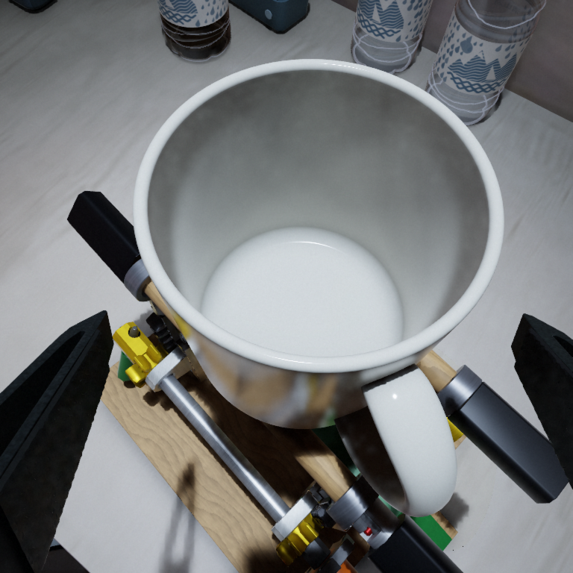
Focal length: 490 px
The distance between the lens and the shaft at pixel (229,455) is 26.6cm.
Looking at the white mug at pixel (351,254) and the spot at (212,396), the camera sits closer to the white mug at pixel (351,254).
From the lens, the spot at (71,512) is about 31.5cm away.
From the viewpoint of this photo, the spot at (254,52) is 48.8cm away.
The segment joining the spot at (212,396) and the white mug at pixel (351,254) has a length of 17.1cm.
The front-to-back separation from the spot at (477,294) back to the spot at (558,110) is 35.3cm.
